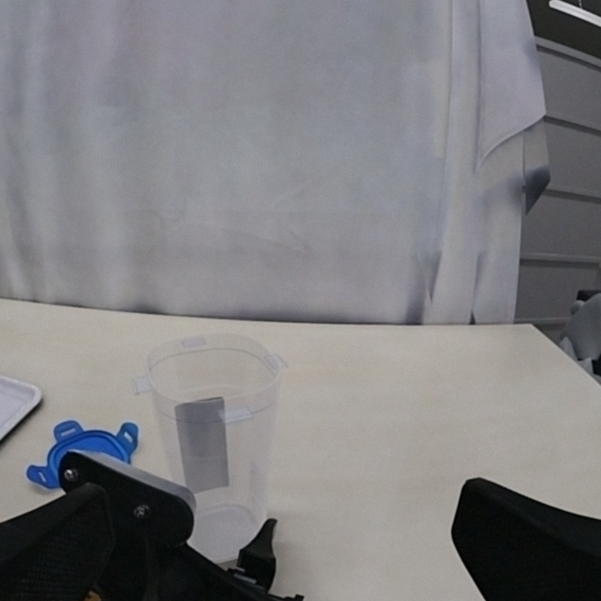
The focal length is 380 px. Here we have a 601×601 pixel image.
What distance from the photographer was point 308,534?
0.273 meters

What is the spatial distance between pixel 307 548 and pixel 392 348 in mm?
373

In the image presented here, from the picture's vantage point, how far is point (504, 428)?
0.396 m

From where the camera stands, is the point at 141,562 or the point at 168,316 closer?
the point at 141,562

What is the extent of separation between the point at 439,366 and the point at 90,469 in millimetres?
492

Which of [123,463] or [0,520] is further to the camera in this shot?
[0,520]

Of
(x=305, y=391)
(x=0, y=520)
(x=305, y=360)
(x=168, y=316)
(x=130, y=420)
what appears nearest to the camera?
(x=0, y=520)

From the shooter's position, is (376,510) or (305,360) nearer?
(376,510)

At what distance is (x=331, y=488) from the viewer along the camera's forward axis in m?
0.324

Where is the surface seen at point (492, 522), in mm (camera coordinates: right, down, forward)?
(49, 57, 77)

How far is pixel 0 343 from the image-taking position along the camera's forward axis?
0.487m

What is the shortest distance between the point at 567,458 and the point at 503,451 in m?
0.082

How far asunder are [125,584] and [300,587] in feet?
0.487

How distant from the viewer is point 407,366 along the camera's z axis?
538 millimetres

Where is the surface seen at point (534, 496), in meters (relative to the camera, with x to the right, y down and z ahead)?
(0.230, 0.197, 0.292)

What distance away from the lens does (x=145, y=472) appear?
0.560 ft

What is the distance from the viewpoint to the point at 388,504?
1.000 ft

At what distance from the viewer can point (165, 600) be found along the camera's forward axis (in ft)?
0.468

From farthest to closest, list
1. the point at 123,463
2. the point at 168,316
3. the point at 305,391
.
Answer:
the point at 168,316
the point at 305,391
the point at 123,463

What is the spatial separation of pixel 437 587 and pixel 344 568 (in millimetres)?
74

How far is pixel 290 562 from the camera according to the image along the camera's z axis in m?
0.247

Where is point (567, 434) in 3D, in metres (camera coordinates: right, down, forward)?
(0.327, 0.172, 0.369)

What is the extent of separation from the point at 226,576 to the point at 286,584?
0.276 feet
